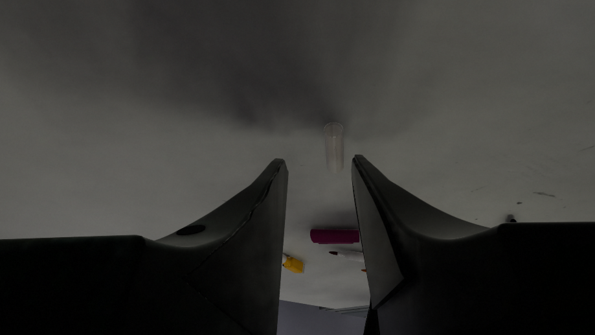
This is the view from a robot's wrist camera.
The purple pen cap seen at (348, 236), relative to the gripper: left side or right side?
right
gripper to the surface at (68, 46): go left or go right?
left
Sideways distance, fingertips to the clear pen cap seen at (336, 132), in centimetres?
right: 0.8 cm
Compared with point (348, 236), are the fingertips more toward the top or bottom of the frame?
top
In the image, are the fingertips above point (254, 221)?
yes
